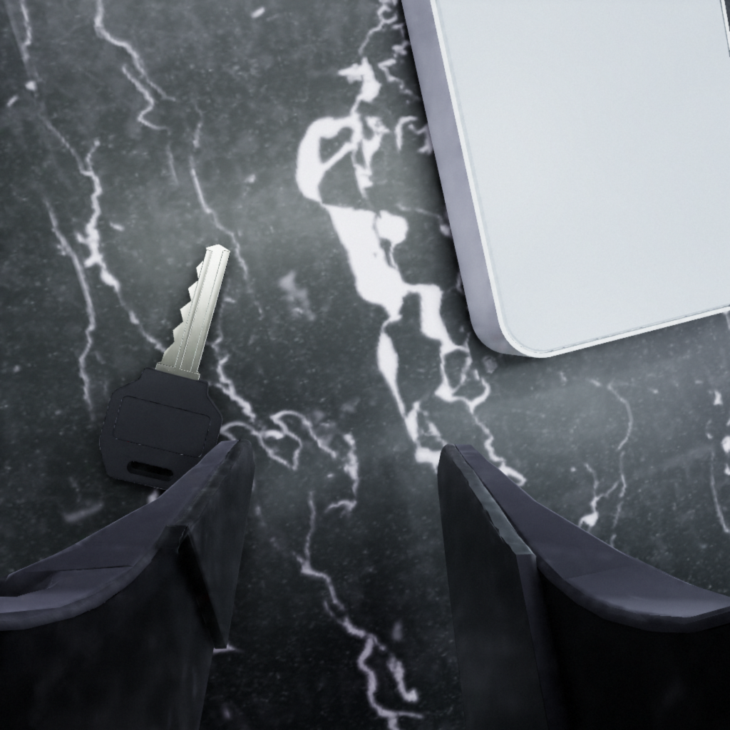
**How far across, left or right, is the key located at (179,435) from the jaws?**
Left 4.0 centimeters

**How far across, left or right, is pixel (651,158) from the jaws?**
Right 7.0 centimeters

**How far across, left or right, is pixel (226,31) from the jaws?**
Left 3.0 centimeters

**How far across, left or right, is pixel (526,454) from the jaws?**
Right 4.6 centimeters

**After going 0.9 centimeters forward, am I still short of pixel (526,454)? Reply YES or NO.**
YES

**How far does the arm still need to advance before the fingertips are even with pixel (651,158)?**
6.0 centimeters

